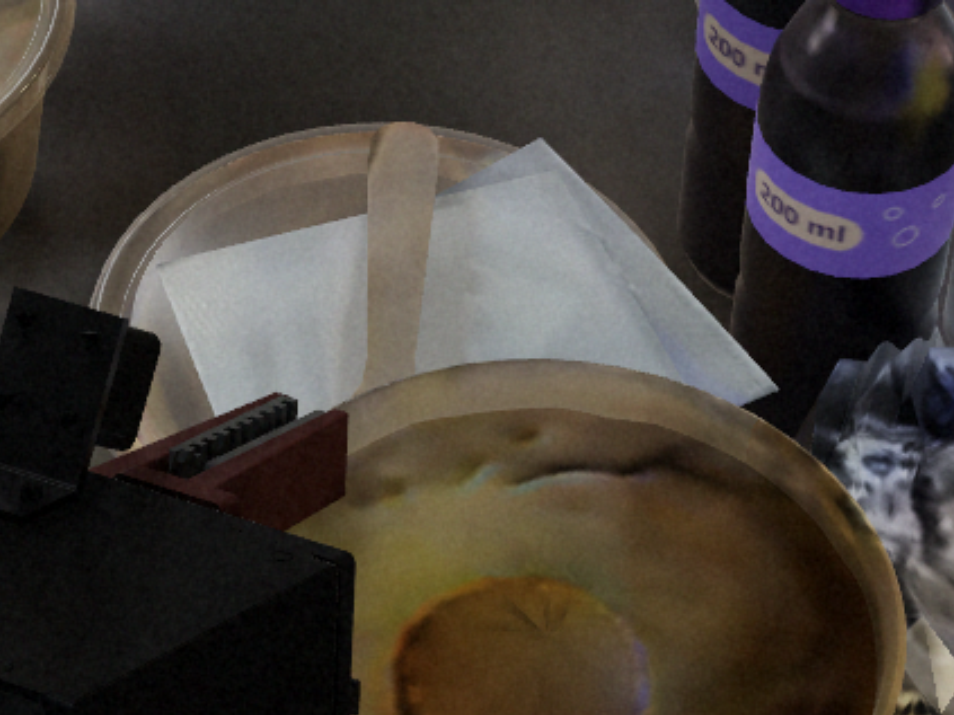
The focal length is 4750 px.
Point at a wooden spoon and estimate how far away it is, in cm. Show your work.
Location: (395, 321)
Endpoints: (367, 259), (425, 263)
Apparent size = sqrt((425 - 367)^2 + (263 - 259)^2) = 58 px
Physical size ≈ 1.4 cm
Distance from the camera = focal length * physical size / apparent size = 4750 * 1.4 / 58 = 114.7 cm
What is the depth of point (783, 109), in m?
1.085
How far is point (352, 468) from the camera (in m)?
1.010
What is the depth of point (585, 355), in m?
1.107
